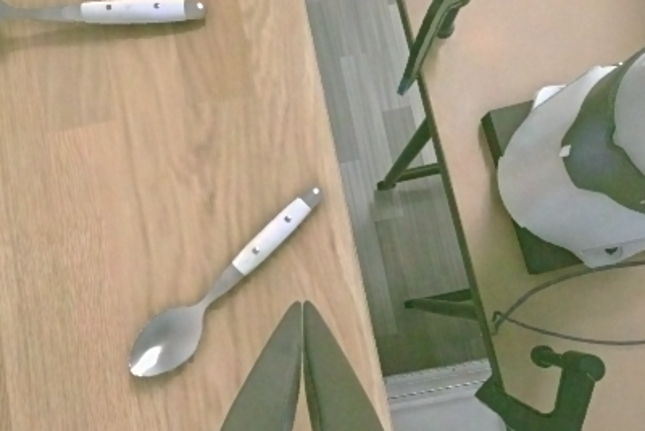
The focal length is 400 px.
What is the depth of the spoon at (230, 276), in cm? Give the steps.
Actual size ≈ 17.0 cm
Opposite edges: (134, 374), (320, 187)
Size in the image = √((320 − 134)² + (374 − 187)²) = 264 px
Depth = focal length × actual size / size in the image = 400 × 17.0 / 264 = 25.8 cm
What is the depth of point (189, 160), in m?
0.281
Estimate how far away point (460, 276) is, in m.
1.170
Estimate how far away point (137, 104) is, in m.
0.286
